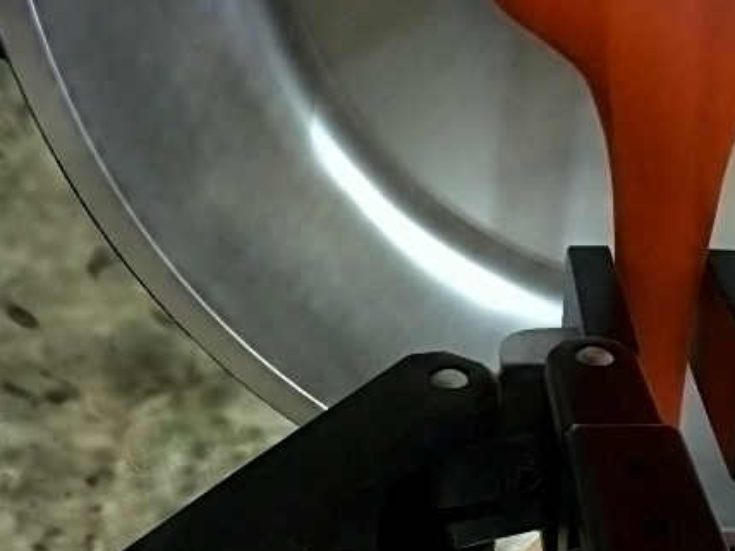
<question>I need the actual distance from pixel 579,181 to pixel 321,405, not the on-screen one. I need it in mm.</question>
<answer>83</answer>
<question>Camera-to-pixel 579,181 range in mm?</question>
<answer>244</answer>
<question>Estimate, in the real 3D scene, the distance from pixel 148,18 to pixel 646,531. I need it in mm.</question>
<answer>154</answer>
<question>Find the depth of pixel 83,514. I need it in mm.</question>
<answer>410</answer>
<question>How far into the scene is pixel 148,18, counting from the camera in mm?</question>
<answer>204</answer>
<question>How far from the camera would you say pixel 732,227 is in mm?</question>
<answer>249</answer>
